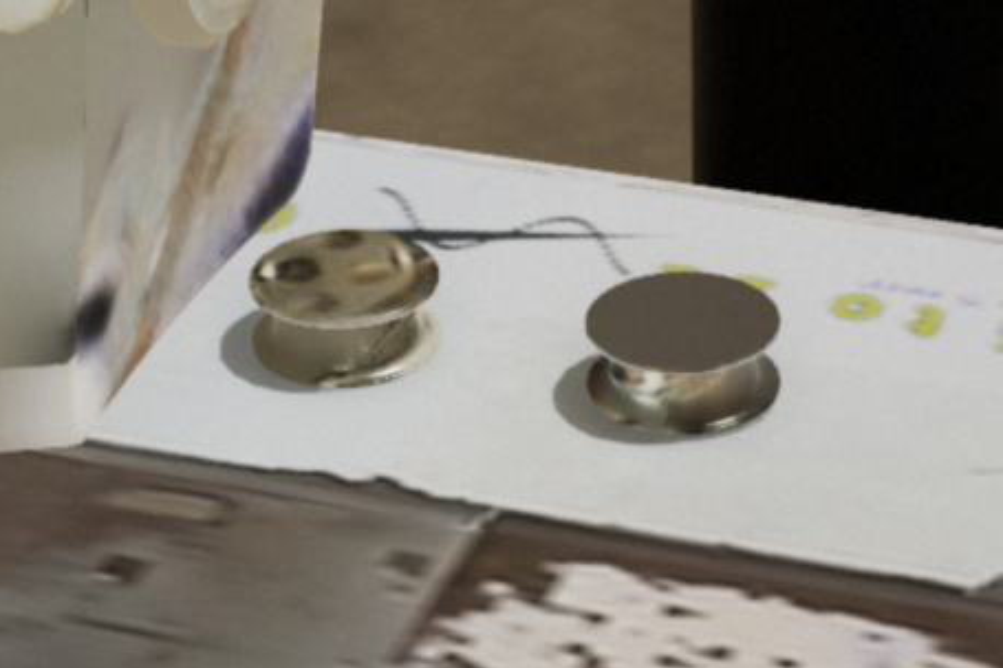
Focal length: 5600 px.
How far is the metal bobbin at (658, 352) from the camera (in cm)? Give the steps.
Real size ≈ 2.0 cm
Opposite edges: (601, 352), (764, 352)
Size in pixels = 764 − 601 = 163 px
Distance from the camera = focal length × real size ÷ size in pixels = 5600 × 2.0 ÷ 163 = 68.7 cm
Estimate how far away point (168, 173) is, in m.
0.54
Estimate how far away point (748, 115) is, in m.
1.08
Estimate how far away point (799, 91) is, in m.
1.07
